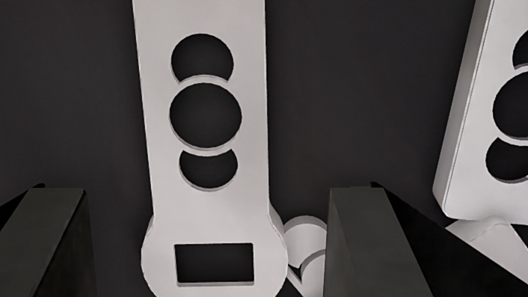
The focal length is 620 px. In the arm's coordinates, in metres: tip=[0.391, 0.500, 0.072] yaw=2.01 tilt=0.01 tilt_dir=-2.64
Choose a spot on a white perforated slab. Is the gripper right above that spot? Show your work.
White perforated slab: at (172, 7)
Where the gripper would land: (216, 195)
Error right in the picture ≈ -0.005 m
Error up in the picture ≈ 0.029 m
Picture right, in the arm's axes = (cos(yaw), sin(yaw)) = (cos(2.01), sin(2.01)) = (-0.425, 0.905)
Picture up, in the arm's axes = (-sin(yaw), cos(yaw)) = (-0.905, -0.425)
Move = error right * picture right + error up * picture up = -0.005 * (-0.425, 0.905) + 0.029 * (-0.905, -0.425) = (-0.024, -0.017) m
New position = tip + move = (0.391, 0.500) + (-0.024, -0.017) = (0.367, 0.483) m
Distance to move = sqrt((-0.024)^2 + (-0.017)^2) = 0.029 m
Lined up (within 0.02 m)? 0.029 >= 0.02, so no
